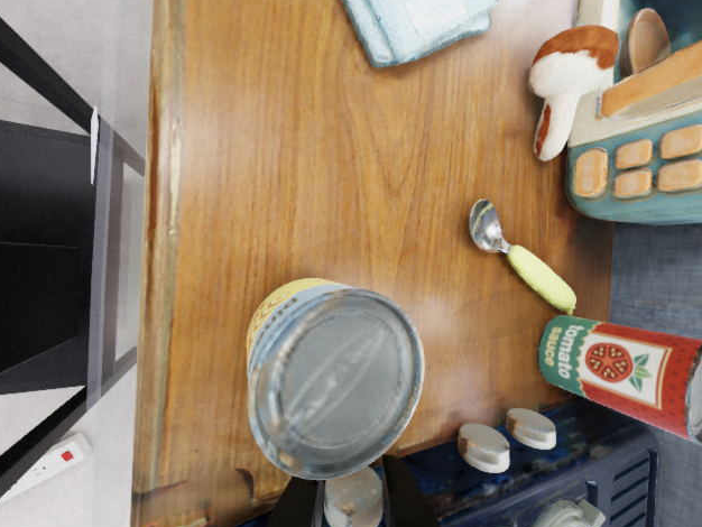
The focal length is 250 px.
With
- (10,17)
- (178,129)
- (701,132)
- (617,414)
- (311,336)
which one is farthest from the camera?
(10,17)

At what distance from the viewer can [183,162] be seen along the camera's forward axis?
114mm

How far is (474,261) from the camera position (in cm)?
18.8

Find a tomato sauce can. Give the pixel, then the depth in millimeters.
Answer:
[628, 373], 167 millimeters

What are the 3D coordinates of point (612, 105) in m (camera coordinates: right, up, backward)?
(0.195, 0.117, -0.187)

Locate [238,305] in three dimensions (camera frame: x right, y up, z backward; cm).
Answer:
(-5.6, -2.1, -12.4)

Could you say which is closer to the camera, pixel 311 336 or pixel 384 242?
pixel 311 336

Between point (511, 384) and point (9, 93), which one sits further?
point (9, 93)

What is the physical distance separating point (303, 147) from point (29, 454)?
492 millimetres

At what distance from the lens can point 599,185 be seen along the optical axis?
0.652 feet

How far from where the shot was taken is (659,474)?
0.221 m

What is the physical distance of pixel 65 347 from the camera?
0.469 metres

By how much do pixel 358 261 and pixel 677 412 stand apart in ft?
0.690

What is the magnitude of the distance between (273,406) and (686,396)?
0.760ft

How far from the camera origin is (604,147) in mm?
200

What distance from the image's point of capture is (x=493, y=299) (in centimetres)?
19.7

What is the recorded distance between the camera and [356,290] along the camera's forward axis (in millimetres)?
87

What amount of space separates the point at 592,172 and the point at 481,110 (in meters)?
0.108
